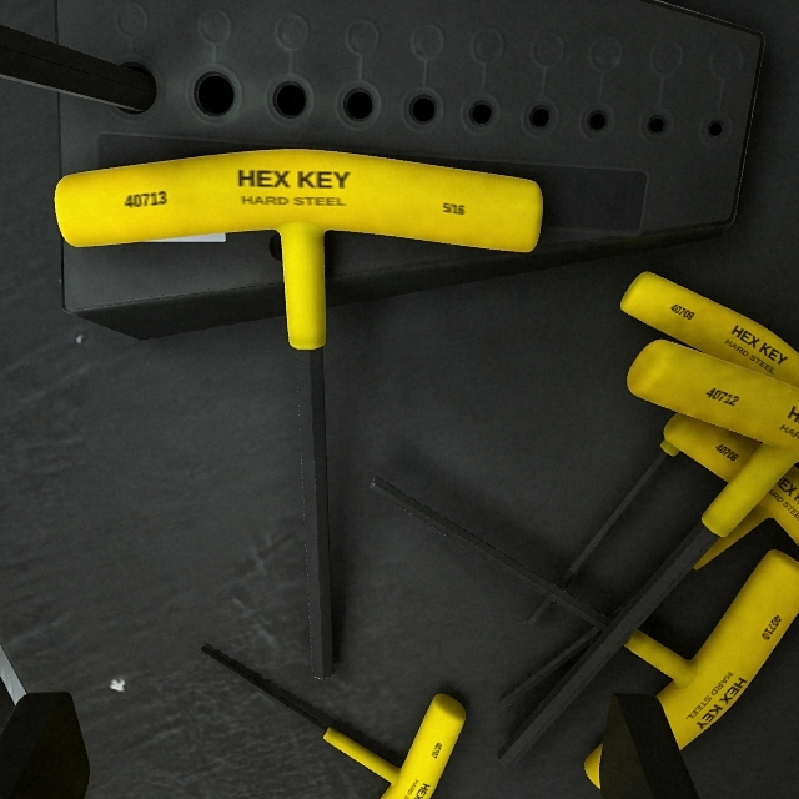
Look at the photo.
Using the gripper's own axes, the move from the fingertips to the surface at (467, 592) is 3.4 centimeters right, 7.8 centimeters down and 11.1 centimeters forward.
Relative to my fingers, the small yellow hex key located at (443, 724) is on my right.
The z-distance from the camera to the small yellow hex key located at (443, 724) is 27.1 centimeters.
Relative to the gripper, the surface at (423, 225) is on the right.
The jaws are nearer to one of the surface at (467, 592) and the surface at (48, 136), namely the surface at (467, 592).
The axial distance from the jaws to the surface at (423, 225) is 10.0 centimeters.
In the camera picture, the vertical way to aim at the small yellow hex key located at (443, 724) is down.
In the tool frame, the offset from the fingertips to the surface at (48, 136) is 11.2 centimeters left, 7.0 centimeters up and 17.6 centimeters forward.
